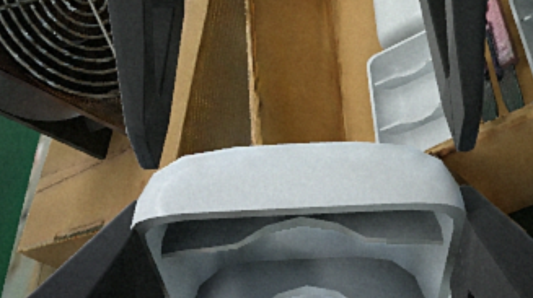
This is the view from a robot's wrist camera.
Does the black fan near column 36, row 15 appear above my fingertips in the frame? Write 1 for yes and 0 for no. 1
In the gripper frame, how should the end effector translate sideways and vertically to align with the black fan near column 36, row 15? 12.1 cm left, 8.8 cm down
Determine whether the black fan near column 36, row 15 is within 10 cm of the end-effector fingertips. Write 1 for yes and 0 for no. 0
